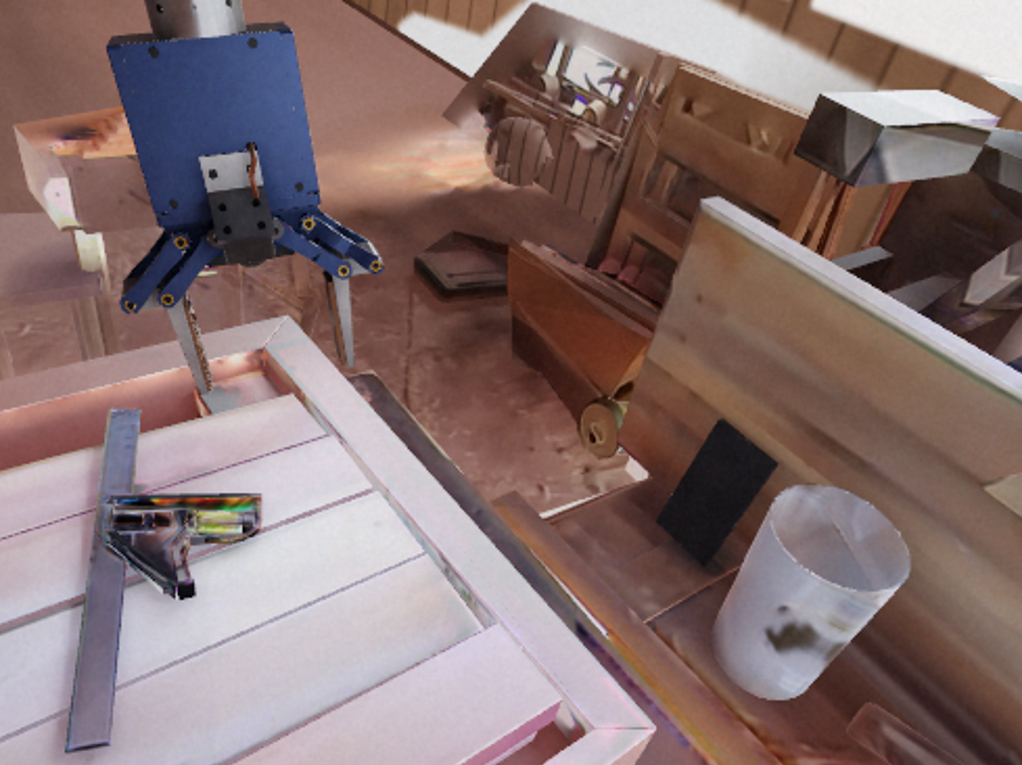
In real life, the white plastic container at (x=805, y=590) is about 21.6 centimeters long.
Relative to the camera, the white plastic container at (x=805, y=590) sits at a depth of 67.9 centimeters.
